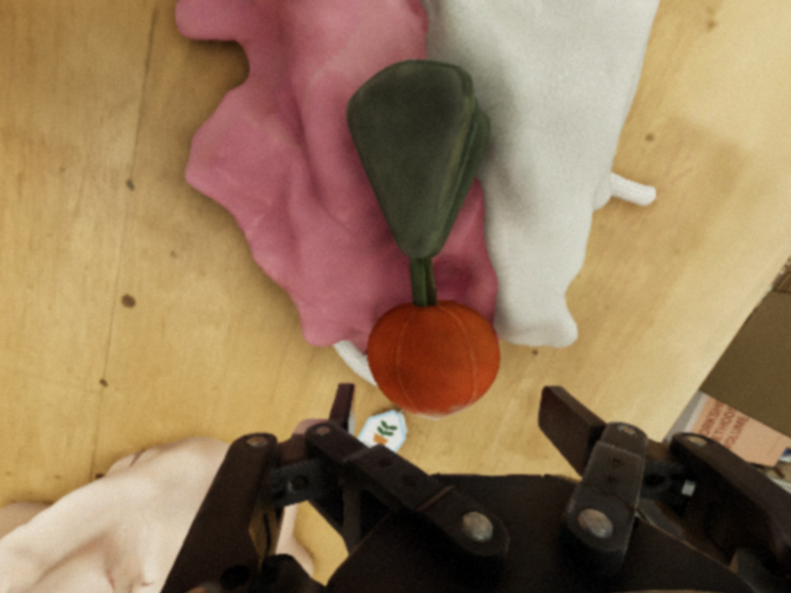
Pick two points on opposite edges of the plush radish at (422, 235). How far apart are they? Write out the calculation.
Physical span: about 17.0 cm
Endpoints: (416, 59), (429, 418)
Apparent span = sqrt((429 - 416)^2 + (418 - 59)^2) = 359 px
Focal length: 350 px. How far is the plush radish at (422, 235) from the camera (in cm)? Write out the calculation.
Distance = focal length * physical span / apparent span = 350 * 17.0 / 359 = 16.6 cm
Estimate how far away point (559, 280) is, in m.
0.213
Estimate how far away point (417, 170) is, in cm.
16.4
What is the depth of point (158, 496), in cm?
23.9
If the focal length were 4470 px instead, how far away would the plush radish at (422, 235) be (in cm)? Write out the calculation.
Distance = focal length * physical span / apparent span = 4470 * 17.0 / 359 = 211.7 cm
